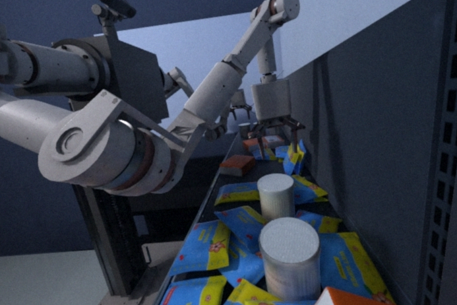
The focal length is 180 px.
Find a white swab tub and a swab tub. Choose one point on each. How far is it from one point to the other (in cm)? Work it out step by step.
White swab tub: at (295, 238), depth ≈ 23.0 cm
Swab tub: at (277, 286), depth ≈ 21.5 cm
Gap across the image ≈ 5.3 cm
Depth gap = 23.0 − 21.5 = 1.5 cm
Straight-line distance = √(gap across the image² + depth gap²) = √(5.3² + 1.5²) = 5.5 cm
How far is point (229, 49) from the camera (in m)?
1.273
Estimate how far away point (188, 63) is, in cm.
130.2
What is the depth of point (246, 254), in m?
0.293
